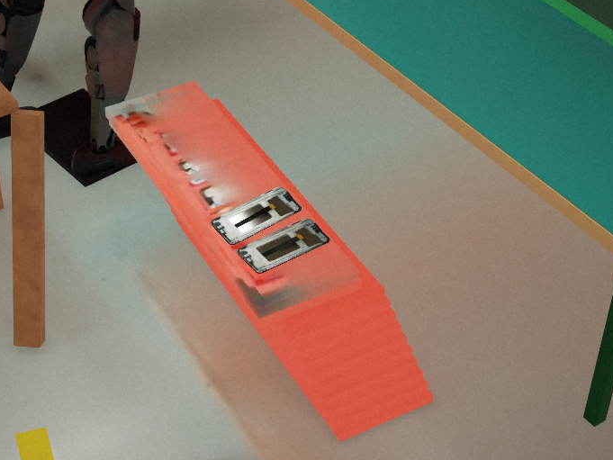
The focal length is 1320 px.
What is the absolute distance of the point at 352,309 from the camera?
2.308m

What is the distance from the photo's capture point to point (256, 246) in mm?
2326

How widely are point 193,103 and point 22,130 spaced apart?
42.6 centimetres

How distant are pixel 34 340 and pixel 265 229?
1.627ft

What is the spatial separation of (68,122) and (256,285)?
93.9 centimetres

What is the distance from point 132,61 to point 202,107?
0.214 m

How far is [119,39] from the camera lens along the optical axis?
271.1 cm

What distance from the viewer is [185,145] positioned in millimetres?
2565

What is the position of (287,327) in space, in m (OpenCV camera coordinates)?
(-0.032, 0.166, 2.247)

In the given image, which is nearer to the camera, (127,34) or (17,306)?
(17,306)

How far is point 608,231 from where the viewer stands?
1636mm

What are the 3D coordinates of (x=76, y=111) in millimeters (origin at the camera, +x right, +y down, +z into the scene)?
(-532, -276, 3051)

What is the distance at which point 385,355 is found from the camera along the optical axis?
2361 millimetres

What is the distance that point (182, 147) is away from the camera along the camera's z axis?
2.560 meters

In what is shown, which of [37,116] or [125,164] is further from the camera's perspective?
[125,164]

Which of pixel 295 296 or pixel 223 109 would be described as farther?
pixel 223 109

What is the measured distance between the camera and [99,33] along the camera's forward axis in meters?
2.682
